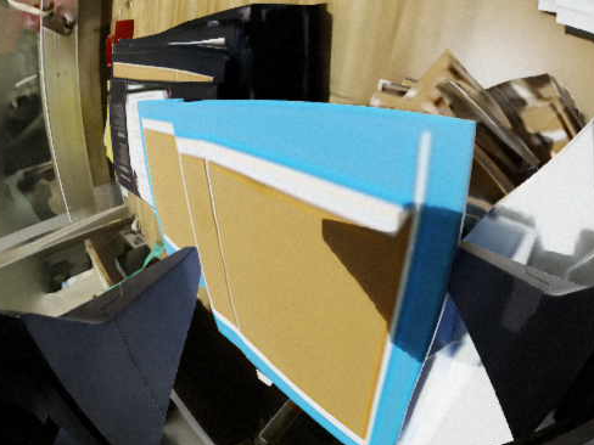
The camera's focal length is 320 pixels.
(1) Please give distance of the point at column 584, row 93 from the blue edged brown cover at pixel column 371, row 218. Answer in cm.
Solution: 20.8 centimeters
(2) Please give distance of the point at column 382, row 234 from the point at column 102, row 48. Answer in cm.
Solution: 127.5 centimeters
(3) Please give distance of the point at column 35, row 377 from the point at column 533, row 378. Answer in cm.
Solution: 11.0 centimeters
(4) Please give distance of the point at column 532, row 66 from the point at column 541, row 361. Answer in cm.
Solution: 22.8 centimeters
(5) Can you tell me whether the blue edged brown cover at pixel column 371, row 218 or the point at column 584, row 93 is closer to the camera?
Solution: the blue edged brown cover at pixel column 371, row 218
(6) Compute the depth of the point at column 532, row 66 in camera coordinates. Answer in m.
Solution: 0.178 meters
